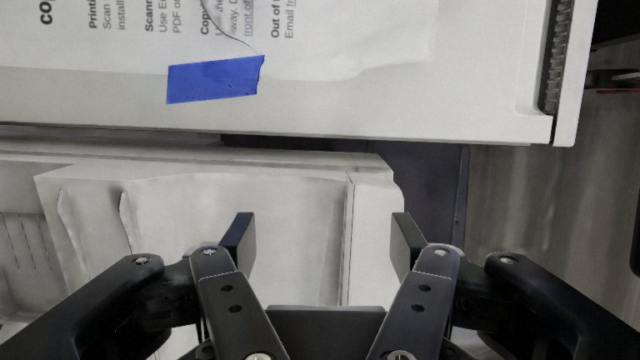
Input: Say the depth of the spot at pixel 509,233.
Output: 129.1cm or so.
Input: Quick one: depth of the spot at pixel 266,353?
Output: Roughly 7.1cm.
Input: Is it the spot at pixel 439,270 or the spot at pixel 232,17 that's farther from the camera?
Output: The spot at pixel 232,17 is further.
